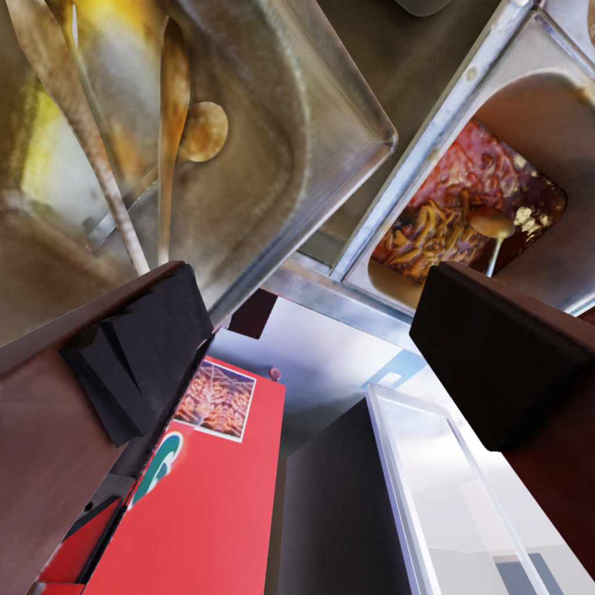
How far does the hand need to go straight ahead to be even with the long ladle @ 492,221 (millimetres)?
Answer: The long ladle @ 492,221: 264 mm.
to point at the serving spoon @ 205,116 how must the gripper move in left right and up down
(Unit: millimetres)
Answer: 96 mm to the left and 87 mm up should do it.
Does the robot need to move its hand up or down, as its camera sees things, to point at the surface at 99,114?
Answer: The gripper should go up.
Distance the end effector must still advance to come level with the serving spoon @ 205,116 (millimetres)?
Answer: About 190 mm.
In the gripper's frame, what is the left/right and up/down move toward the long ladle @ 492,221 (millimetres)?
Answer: In the end effector's frame, pointing the fingers straight at the long ladle @ 492,221 calls for a shift of 268 mm to the right and 16 mm down.
